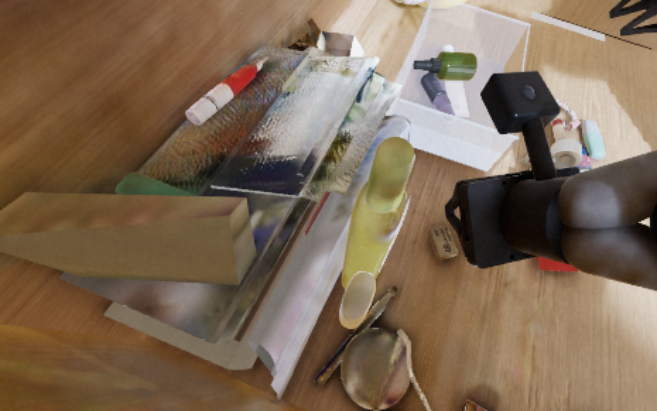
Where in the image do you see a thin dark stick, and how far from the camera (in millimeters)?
[322,379], 291 millimeters

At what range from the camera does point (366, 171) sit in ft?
0.792

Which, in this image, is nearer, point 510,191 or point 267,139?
point 510,191

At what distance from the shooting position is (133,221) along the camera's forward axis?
154mm

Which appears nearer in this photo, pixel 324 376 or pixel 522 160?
pixel 324 376

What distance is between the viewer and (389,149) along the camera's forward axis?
0.145 metres

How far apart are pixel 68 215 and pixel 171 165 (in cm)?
9.1

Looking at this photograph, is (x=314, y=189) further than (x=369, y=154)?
No

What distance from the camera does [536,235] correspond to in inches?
6.73

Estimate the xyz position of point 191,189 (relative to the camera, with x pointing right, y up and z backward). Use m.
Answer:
(-0.093, 0.011, -0.228)

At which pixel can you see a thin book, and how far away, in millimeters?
(214, 311), 198 millimeters

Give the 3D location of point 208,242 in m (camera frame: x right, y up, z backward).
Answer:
(-0.061, -0.019, -0.169)

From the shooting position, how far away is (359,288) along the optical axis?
0.234 metres

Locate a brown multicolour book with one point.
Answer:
(198, 154)

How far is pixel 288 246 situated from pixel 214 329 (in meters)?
0.075

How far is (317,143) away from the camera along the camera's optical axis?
0.240 m

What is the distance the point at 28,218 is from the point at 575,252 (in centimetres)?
27.3

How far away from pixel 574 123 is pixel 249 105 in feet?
1.606

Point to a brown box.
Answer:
(181, 242)

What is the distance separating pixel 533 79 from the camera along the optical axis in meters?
0.198

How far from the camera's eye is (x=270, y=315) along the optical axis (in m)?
0.194
